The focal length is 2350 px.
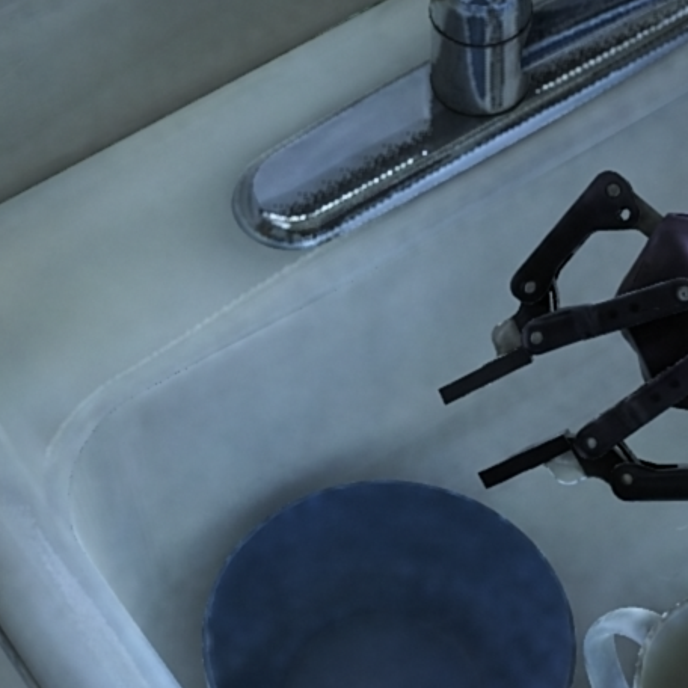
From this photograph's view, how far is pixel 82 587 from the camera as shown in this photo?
92.7cm

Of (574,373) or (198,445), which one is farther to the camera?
(574,373)

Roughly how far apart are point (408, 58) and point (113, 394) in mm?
226

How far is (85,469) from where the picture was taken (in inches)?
39.05

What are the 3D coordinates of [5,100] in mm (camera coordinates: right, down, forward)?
(-151, -109, 1045)

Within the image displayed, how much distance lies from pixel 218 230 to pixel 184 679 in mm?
219

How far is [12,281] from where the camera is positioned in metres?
1.03

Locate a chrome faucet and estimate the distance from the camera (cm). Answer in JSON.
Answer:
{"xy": [559, 38], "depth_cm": 102.1}

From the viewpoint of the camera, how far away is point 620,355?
47.15 inches

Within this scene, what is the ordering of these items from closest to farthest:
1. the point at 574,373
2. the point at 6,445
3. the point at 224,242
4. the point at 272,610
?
the point at 6,445 → the point at 224,242 → the point at 272,610 → the point at 574,373

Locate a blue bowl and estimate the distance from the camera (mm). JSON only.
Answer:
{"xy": [462, 658], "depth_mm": 1116}

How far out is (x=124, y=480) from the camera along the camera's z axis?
102.9 cm

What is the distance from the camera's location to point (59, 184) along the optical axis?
3.475 feet

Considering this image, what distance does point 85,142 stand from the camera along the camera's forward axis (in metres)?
1.08

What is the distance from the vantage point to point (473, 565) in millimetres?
1120

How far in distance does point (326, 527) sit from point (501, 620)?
0.09m

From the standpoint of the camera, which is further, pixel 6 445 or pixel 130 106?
pixel 130 106

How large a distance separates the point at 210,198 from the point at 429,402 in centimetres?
16.1

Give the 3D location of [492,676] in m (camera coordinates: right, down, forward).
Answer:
(0.070, 0.157, 1.107)
